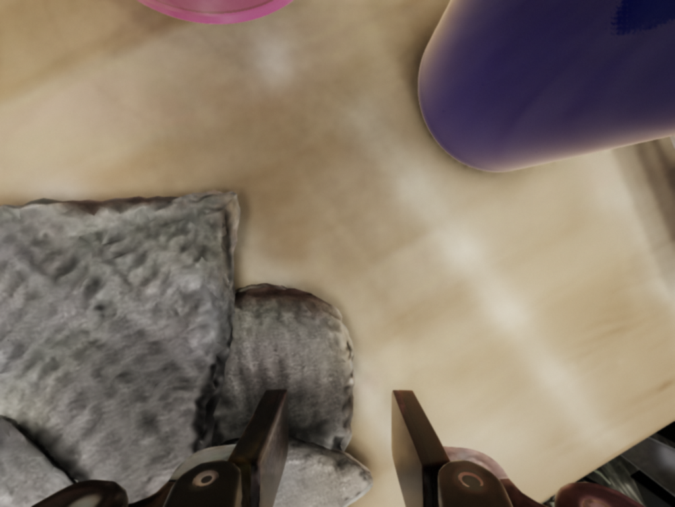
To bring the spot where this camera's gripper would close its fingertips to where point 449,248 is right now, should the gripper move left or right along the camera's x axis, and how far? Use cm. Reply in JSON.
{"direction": "right", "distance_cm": 4.5}

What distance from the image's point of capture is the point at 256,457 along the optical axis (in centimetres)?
6.5

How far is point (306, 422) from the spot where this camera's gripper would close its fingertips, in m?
0.018

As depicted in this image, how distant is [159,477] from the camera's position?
0.105m

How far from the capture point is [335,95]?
11.4 cm

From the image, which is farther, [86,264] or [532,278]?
[532,278]

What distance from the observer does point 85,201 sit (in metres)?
0.102

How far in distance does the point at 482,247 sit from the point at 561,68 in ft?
0.243

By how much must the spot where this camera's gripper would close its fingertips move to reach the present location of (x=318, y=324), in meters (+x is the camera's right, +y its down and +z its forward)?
(-0.007, -0.029, 0.011)

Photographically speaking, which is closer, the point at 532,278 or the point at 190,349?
the point at 190,349

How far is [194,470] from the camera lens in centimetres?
5.7

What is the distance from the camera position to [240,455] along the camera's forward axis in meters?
0.066

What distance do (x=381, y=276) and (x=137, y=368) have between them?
9.1 cm

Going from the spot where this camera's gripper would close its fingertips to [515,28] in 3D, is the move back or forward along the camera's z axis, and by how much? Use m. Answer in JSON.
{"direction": "back", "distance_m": 0.039}

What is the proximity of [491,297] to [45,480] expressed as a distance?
0.171 meters

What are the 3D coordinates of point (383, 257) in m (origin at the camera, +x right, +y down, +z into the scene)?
(0.018, 0.001, 0.119)

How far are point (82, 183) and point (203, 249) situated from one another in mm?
48

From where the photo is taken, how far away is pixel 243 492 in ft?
0.209

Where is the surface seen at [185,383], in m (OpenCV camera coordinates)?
(-0.053, 0.045, 0.105)

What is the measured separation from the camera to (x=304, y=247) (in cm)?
11.5

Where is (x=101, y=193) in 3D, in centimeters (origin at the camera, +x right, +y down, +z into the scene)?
(-8.2, -2.1, 10.6)

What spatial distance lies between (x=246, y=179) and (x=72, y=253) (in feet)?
0.203

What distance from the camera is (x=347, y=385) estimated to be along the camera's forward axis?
11.4cm

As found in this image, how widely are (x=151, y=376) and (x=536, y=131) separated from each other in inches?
5.43
